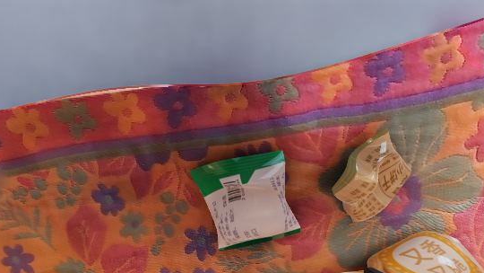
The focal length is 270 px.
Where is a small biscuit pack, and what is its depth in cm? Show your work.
Position in the image: (376, 162)
Opposite edges: (339, 199), (400, 157)
Size in the image = √((400 - 339)² + (199 - 157)²) = 74 px
True size ≈ 5.1 cm
Depth = focal length · true size / size in the image = 270 · 5.1 / 74 = 18.6 cm
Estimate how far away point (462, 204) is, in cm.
21.7
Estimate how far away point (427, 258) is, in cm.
19.8
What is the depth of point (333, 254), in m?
0.232
